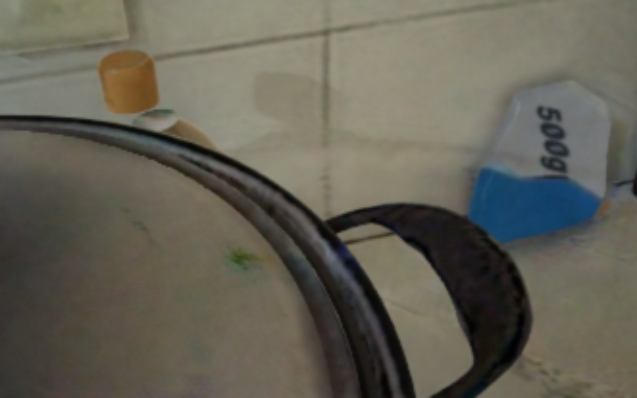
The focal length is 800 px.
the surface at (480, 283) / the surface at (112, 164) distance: 15.0 centimeters
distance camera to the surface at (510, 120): 66.3 centimeters
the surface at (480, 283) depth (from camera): 28.3 centimeters
